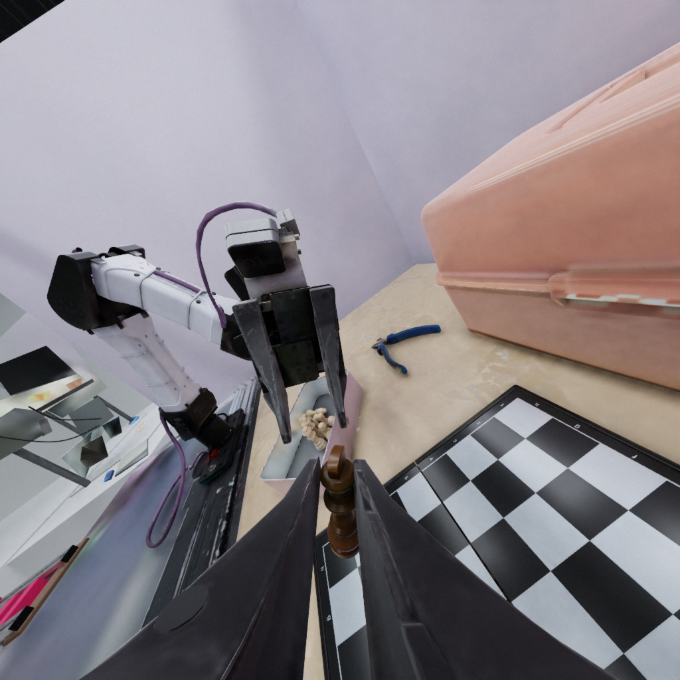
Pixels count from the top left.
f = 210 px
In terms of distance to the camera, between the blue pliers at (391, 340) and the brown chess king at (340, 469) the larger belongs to the blue pliers.
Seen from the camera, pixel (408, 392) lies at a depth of 338 mm.
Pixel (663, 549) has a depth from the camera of 121 mm.
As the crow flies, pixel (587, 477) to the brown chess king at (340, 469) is 197 mm.
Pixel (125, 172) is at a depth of 552 mm.
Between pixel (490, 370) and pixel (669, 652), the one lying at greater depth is pixel (490, 370).
